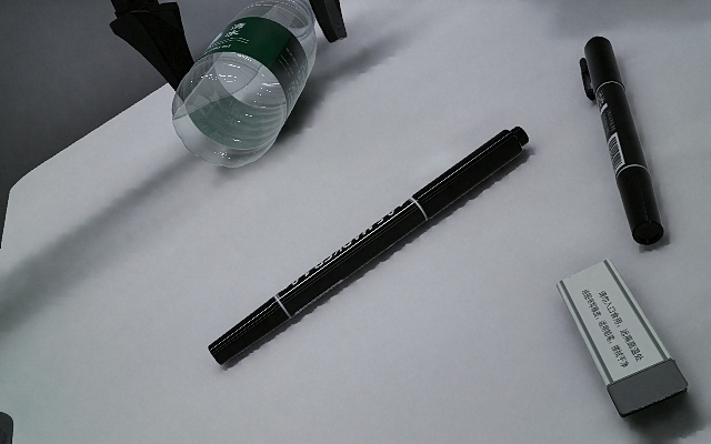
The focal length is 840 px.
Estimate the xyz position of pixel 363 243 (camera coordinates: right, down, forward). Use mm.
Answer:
(3, 8, 305)

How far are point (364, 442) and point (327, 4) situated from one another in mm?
326

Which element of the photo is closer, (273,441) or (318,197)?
(273,441)

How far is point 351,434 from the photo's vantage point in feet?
0.78

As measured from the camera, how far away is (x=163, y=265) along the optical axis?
40.9 centimetres

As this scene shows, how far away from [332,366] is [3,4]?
604 mm

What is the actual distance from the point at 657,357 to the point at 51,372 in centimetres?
27.6

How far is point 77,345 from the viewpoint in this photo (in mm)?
382

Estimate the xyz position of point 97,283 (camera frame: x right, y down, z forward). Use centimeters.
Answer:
(-13.4, 3.2, 43.5)

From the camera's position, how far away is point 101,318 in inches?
15.54

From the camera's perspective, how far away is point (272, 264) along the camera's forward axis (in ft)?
1.15

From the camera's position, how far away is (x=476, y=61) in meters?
0.42

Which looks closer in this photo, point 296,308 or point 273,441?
point 273,441

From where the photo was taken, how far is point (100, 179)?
605 mm

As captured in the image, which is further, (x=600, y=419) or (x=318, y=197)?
(x=318, y=197)

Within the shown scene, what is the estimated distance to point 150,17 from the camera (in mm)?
522

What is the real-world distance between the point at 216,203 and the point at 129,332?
0.10m

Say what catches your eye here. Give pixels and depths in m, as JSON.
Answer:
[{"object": "clear water bottle", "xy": [267, 62], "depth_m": 0.459}, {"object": "black pen", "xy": [628, 184], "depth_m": 0.251}]
